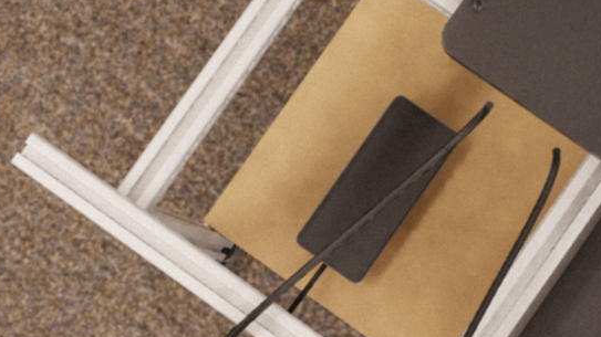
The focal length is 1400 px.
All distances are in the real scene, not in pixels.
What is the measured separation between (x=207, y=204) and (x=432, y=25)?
294 mm

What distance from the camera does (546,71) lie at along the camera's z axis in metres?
0.722

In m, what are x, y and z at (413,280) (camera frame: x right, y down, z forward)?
(0.088, 0.087, 1.081)

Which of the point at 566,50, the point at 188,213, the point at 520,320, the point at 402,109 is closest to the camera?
the point at 566,50

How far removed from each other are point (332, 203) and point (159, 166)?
30.4 centimetres

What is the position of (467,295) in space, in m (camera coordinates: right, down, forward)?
(0.129, 0.099, 1.077)

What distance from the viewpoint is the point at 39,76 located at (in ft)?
4.240

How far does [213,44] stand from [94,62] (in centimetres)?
11.0

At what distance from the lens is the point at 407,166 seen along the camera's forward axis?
1053 mm

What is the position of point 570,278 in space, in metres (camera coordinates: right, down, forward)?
(0.157, 0.064, 0.807)

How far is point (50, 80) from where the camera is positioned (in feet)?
4.236

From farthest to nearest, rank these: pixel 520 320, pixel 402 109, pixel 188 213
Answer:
pixel 188 213 → pixel 402 109 → pixel 520 320

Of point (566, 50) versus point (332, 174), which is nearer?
point (566, 50)

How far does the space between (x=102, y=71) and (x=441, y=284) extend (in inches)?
15.79

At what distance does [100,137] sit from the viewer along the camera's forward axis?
1.283 meters

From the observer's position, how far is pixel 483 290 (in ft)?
3.533

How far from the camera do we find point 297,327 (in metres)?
0.727

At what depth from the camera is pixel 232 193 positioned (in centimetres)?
109.7

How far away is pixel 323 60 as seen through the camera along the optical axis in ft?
3.616

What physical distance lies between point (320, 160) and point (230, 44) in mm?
339

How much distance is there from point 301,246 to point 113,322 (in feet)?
0.923

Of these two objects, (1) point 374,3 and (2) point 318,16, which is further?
(2) point 318,16

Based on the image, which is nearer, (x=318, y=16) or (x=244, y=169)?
(x=244, y=169)
